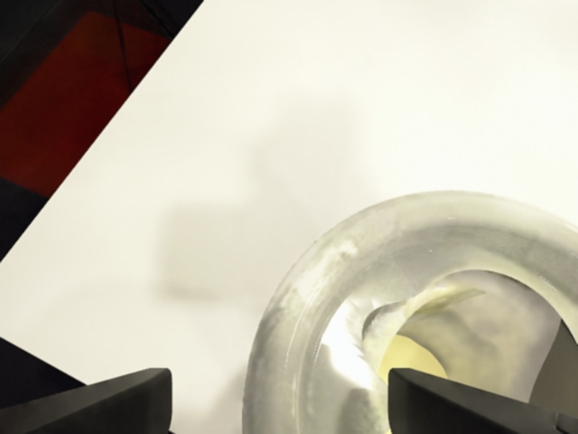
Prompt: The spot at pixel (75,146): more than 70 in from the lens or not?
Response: No

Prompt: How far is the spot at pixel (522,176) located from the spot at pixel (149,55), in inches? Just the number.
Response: 49.4

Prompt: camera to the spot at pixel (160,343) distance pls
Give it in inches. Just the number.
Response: 11.9

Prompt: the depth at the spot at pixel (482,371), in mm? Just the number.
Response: 179

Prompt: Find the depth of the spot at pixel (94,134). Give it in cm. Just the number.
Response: 123.0

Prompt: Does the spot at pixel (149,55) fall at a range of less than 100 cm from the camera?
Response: No

